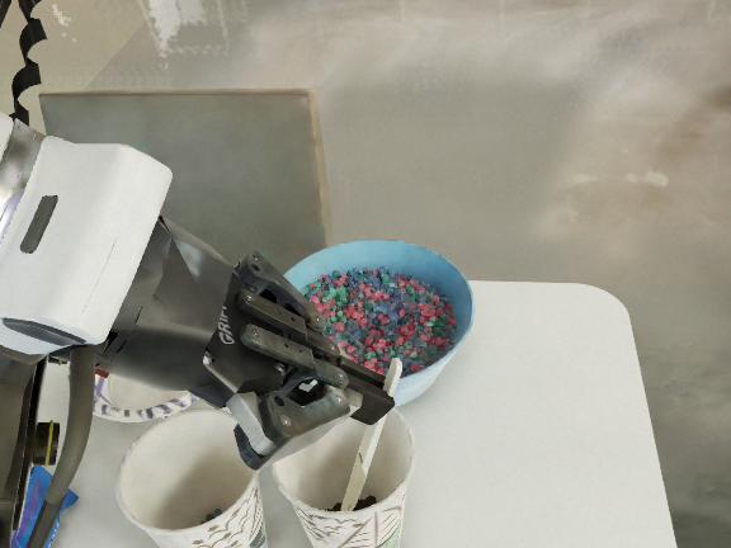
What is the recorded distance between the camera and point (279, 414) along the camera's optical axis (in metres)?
0.293

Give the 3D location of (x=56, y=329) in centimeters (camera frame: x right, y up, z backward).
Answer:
(-9.7, -1.7, -21.2)

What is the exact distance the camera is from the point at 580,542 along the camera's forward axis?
1.591 ft

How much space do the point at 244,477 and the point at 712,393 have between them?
51.19 inches

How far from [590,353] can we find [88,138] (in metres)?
0.721

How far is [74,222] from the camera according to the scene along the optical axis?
0.213m

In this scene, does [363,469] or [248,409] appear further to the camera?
[363,469]

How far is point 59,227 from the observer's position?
0.709 feet

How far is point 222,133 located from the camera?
90.7cm

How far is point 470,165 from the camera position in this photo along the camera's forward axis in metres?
2.230

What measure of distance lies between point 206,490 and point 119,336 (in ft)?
0.849

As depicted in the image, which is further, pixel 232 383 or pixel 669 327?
pixel 669 327

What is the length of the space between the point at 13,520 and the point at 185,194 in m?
0.734

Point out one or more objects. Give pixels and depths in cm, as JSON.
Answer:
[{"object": "cream knife", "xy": [355, 492], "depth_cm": 43.1}]

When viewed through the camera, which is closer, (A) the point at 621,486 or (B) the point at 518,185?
(A) the point at 621,486

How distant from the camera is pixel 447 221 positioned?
79.38 inches

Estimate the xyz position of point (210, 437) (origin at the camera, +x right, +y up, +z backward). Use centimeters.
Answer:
(-10.5, -11.0, -46.2)

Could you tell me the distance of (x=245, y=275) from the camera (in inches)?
14.34
